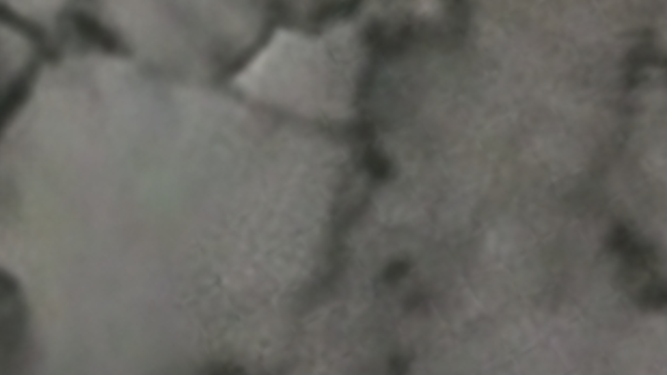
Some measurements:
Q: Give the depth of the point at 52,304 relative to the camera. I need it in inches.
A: Its depth is about 6.8 in.
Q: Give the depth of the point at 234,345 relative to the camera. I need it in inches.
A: Its depth is about 6.8 in.
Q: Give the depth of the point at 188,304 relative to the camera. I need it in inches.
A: Its depth is about 6.8 in.
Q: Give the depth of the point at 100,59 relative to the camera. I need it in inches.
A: Its depth is about 6.9 in.
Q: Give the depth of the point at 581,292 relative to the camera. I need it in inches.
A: Its depth is about 6.9 in.
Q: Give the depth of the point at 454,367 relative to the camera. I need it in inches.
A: Its depth is about 6.9 in.
